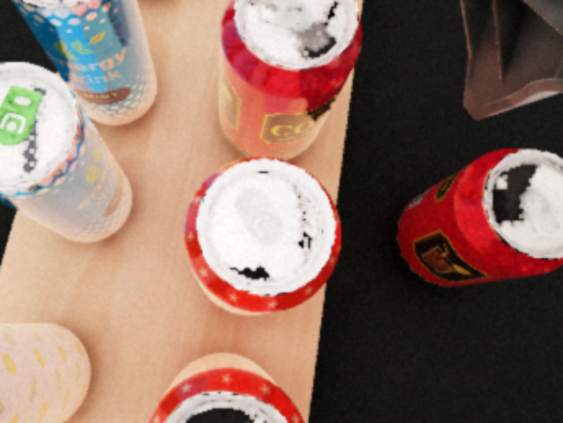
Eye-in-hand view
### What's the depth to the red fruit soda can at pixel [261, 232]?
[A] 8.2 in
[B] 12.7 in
[A]

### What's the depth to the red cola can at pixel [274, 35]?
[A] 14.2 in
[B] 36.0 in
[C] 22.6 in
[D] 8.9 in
[D]

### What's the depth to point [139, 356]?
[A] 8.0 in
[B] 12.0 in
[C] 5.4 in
[B]

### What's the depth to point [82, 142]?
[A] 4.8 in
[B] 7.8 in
[B]

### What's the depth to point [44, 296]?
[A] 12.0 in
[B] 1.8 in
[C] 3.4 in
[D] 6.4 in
[A]

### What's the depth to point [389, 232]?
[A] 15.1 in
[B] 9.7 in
[A]

